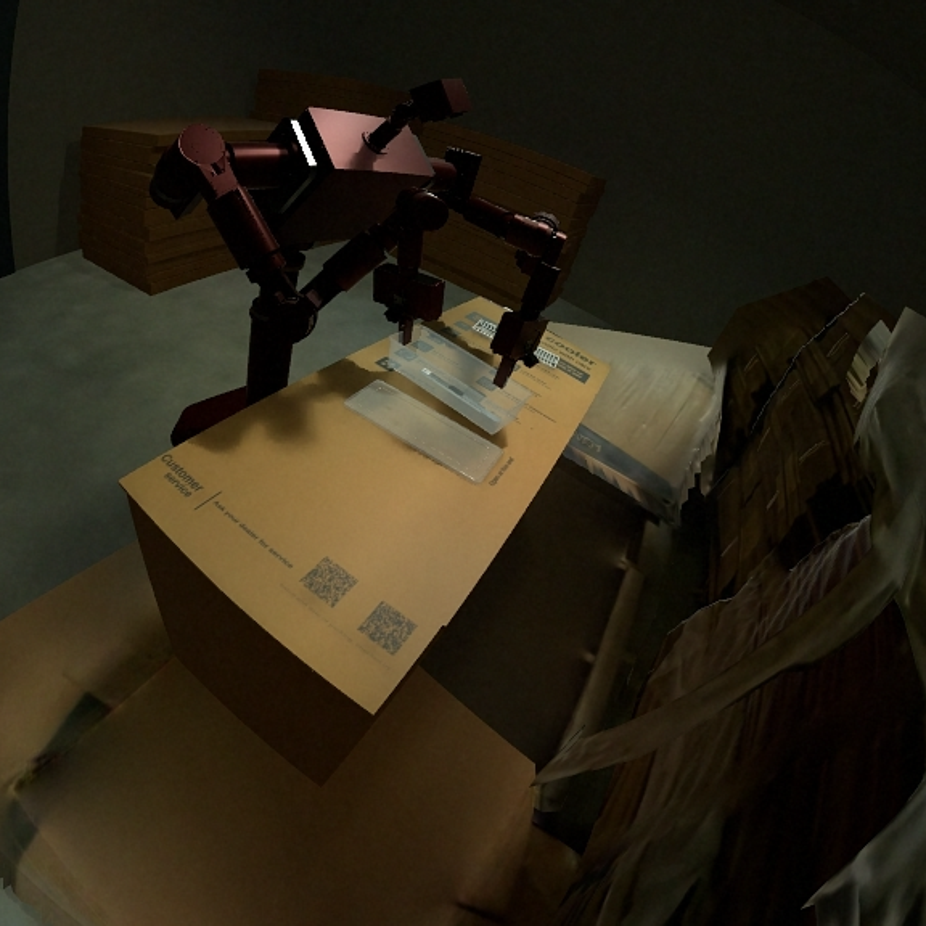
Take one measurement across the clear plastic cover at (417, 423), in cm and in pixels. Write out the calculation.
True size ~ 28.7 cm
Opposite edges: (361, 390), (491, 468)
Size in pixels = sqrt((491 - 361)**2 + (468 - 390)**2) = 152 px
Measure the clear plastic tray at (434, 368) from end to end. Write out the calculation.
True size ~ 29.2 cm
Opposite edges: (393, 334), (516, 416)
Size in pixels = sqrt((516 - 393)**2 + (416 - 334)**2) = 148 px
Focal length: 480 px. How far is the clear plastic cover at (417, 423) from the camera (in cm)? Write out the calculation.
Depth = focal length * true size / size in pixels = 480 * 28.7 / 152 = 90.6 cm
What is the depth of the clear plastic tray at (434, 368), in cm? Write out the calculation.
Depth = focal length * true size / size in pixels = 480 * 29.2 / 148 = 94.7 cm
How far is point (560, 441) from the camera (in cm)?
97.8
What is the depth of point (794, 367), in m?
1.611
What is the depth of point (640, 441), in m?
2.070
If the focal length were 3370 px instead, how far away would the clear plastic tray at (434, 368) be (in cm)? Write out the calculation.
Depth = focal length * true size / size in pixels = 3370 * 29.2 / 148 = 664.9 cm
